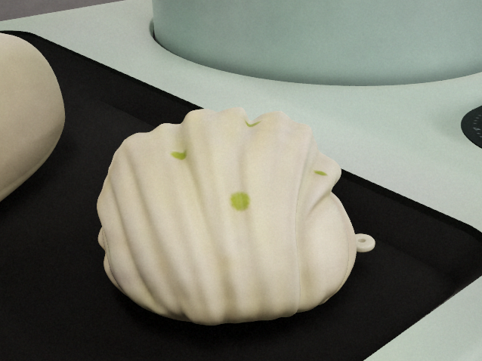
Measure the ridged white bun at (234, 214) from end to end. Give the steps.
True size: about 4.7 cm
Opposite edges: (102, 227), (342, 204)
Size in the image = sqrt((342 - 102)^2 + (227 - 204)^2) = 241 px
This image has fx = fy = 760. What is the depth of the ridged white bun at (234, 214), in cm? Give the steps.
Distance from the camera = focal length * true size / size in the image = 760 * 4.7 / 241 = 14.8 cm
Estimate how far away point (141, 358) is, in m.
0.146
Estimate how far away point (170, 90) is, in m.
0.247
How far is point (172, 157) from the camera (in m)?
0.144
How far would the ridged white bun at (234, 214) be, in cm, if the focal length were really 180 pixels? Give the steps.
Distance from the camera = focal length * true size / size in the image = 180 * 4.7 / 241 = 3.5 cm
